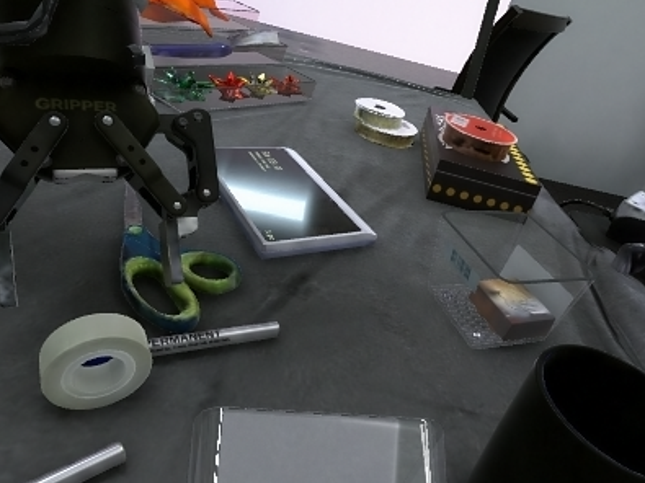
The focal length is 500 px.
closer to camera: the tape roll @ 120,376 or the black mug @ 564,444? the black mug
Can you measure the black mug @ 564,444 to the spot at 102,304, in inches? approximately 11.8 inches
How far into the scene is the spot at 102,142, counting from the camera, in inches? approximately 11.6 inches
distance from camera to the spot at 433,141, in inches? approximately 26.3 inches
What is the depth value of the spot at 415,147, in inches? approximately 30.3 inches
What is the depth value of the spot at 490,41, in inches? approximately 43.9 inches
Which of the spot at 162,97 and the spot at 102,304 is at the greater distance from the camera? the spot at 162,97
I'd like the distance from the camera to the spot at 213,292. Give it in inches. approximately 15.4 inches
